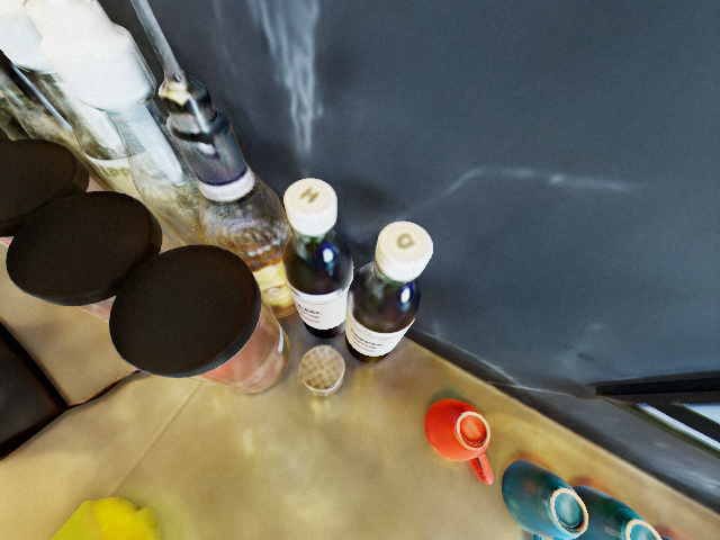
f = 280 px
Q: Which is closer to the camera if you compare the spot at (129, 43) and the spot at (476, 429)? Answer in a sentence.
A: It looks like the spot at (129, 43) is nearer.
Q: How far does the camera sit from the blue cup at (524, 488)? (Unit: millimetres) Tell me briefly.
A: Approximately 281 millimeters.
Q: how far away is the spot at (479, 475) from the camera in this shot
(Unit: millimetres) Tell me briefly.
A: Looks like 299 millimeters.
